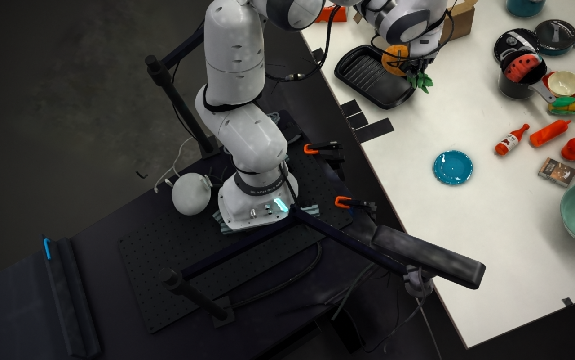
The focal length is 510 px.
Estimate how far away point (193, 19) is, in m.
2.953
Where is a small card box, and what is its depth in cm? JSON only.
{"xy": [548, 171], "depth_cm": 130.4}
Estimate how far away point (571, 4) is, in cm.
154.6
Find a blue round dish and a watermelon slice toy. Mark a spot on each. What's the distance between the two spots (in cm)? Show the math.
Blue round dish: at (453, 163), depth ~ 138.1 cm
Watermelon slice toy: at (513, 70), depth ~ 141.8 cm
Offset in the image plane ~ 31.3 cm
Depth offset = 141.8 - 138.1 = 3.7 cm
Total distance = sqrt(offset in the image plane**2 + depth offset**2) = sqrt(31.3**2 + 3.7**2) = 31.5 cm
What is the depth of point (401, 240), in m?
0.796
